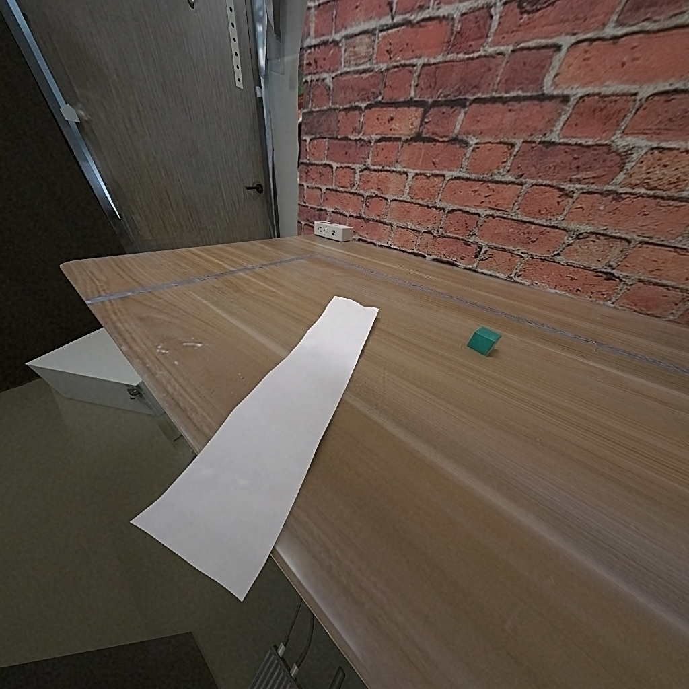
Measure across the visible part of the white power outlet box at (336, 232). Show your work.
Real span ≈ 15.4 cm
Endpoints: (314, 227), (352, 236)
Span in the image = √((352 - 314)² + (236 - 227)²) = 39 px
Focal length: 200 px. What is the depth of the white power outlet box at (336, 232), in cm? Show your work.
Distance from the camera = focal length · real span / span in the image = 200 · 15.4 / 39 = 79.0 cm
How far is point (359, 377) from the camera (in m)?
0.225
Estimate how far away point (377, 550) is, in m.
0.118
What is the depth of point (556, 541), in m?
0.129
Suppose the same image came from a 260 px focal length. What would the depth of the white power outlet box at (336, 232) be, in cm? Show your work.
Distance from the camera = focal length · real span / span in the image = 260 · 15.4 / 39 = 102.7 cm
